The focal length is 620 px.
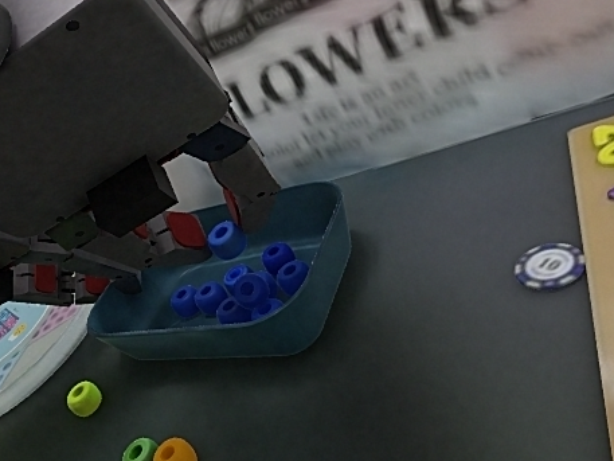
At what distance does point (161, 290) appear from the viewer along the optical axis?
0.604 meters

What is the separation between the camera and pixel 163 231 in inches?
17.51

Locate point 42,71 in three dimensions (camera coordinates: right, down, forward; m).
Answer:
(-0.109, -0.065, 0.237)

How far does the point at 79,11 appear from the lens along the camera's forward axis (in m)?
0.222

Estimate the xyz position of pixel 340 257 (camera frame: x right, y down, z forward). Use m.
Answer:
(0.020, 0.020, 0.492)

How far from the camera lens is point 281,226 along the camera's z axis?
1.848 ft

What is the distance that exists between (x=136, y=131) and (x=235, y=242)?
0.171 meters

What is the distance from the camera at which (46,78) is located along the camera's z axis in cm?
24.1

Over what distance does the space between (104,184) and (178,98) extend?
67mm

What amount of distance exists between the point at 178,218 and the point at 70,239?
0.106 meters

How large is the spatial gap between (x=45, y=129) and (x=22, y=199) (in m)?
0.054

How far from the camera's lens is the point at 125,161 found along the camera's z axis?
31.5 centimetres

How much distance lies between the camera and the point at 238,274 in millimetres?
549

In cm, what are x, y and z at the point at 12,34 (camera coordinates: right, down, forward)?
(-11.8, -7.9, 22.9)

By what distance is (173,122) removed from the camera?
1.005ft

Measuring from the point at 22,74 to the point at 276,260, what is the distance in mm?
322

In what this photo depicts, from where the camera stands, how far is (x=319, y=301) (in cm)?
45.0
